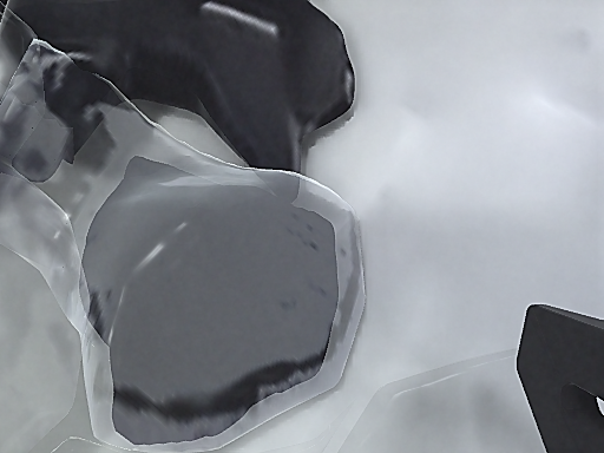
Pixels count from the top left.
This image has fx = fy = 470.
The point at column 584, row 127 — depth (cm)?

19.8 centimetres.

So how far away from us is the point at column 119, row 41 in this picture (cm)?

16.9 centimetres.

So how far away from us is the point at column 414, row 293 in this picture (cm)?

18.5 centimetres.

Quick sanity check: the point at column 571, row 359 more than 4.9 centimetres out from the camera?

Yes.

Distance of the point at column 373, row 326 from the lens (cm)?

18.2 centimetres.

